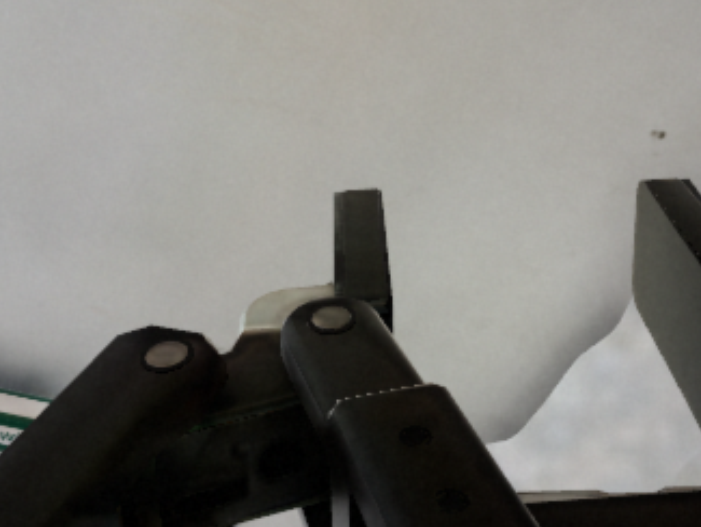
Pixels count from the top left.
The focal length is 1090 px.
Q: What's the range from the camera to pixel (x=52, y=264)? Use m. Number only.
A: 0.278
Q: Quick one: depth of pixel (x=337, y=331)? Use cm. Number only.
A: 12.3
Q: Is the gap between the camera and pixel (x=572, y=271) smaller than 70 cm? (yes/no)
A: Yes.
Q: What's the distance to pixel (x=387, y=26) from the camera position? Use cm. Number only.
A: 24.5
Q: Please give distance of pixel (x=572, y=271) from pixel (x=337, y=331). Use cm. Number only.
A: 16.9
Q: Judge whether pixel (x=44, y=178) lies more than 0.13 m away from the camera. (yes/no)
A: Yes.
